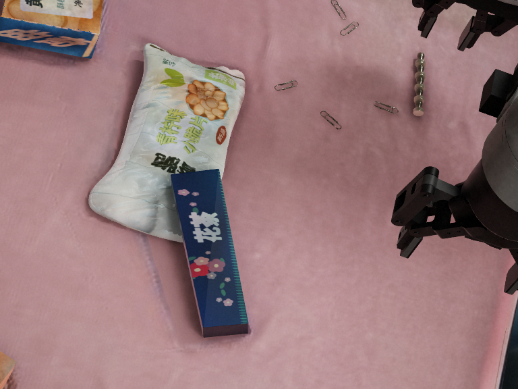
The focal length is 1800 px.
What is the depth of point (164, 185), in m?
1.796
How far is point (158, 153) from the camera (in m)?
1.811
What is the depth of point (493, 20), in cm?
189.7
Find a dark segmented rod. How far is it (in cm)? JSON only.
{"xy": [420, 55], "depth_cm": 198.9}
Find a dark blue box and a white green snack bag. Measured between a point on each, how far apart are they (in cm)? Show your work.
Dark blue box: pixel (213, 228), depth: about 176.2 cm
White green snack bag: pixel (195, 111), depth: about 183.7 cm
Offset in the image plane: about 12.0 cm
Depth offset = 183.7 - 176.2 = 7.5 cm
Distance = sqrt(offset in the image plane^2 + depth offset^2) = sqrt(12.0^2 + 7.5^2) = 14.2 cm
